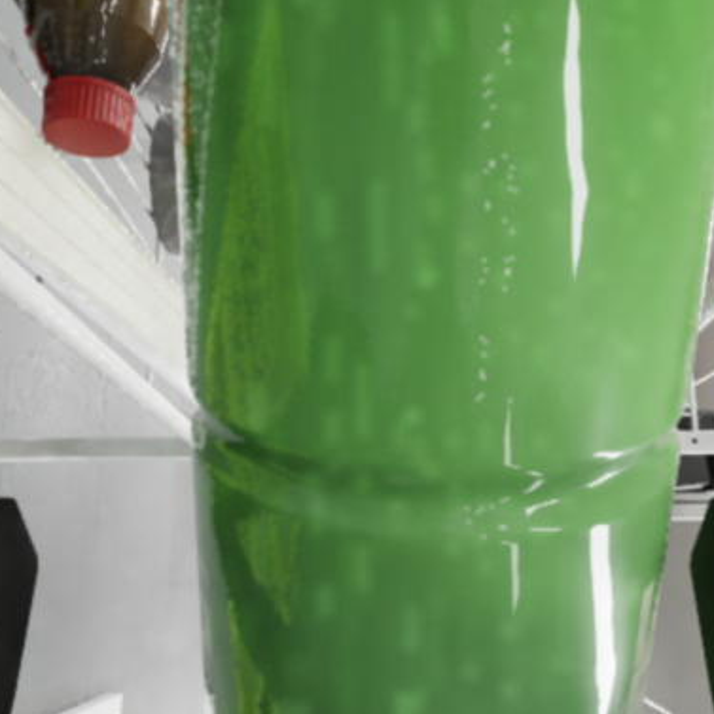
Estimate the camera's range to the off-white strip near [93, 243].

15.7 inches

depth from camera for the spot at pixel [175, 332]

21.2 inches

For this image, is the camera closer to the spot at pixel [707, 319] or not, when compared with the spot at pixel [637, 624]?

no

How much is the distance from the off-white strip near [93, 243] to the spot at pixel [637, 624]?

13.5 inches

What is the distance between the camera and the spot at pixel [264, 616]?

3.7 inches

is the camera less than 5 inches away from the spot at pixel [569, 404]

yes

the depth at the spot at pixel [440, 379]?

3.1 inches

Let me check the distance from the spot at pixel [569, 404] to the spot at pixel [440, 379].

0.5 inches

